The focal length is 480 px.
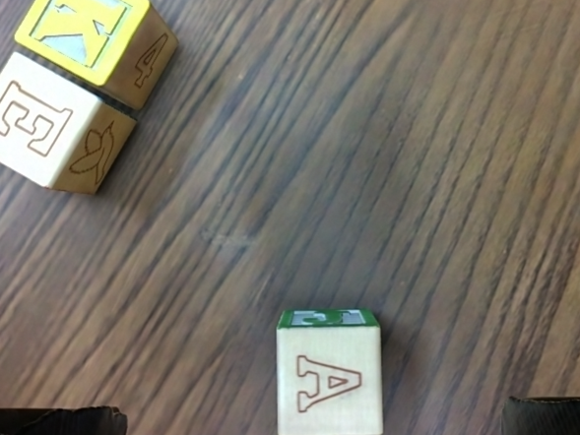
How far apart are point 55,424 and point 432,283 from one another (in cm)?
12.4

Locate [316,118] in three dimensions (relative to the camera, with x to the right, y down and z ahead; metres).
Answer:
(0.009, -0.035, 0.168)

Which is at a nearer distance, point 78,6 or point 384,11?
point 78,6

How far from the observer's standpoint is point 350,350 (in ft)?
0.445

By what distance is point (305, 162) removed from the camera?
167 mm

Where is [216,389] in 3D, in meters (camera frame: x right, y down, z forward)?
(-0.025, 0.058, 0.168)

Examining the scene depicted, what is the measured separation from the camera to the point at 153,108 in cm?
17.1

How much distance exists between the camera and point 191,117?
170mm

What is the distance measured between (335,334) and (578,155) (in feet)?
0.349

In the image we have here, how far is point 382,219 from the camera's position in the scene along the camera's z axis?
16.6 cm

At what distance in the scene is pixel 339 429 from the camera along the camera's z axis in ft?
0.444

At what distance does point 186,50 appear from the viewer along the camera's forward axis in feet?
0.560

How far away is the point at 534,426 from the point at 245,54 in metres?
0.142

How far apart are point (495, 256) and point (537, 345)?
3.3cm

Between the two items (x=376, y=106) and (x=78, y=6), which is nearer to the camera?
(x=78, y=6)

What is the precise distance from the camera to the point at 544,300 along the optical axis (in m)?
0.162

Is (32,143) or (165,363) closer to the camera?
(32,143)
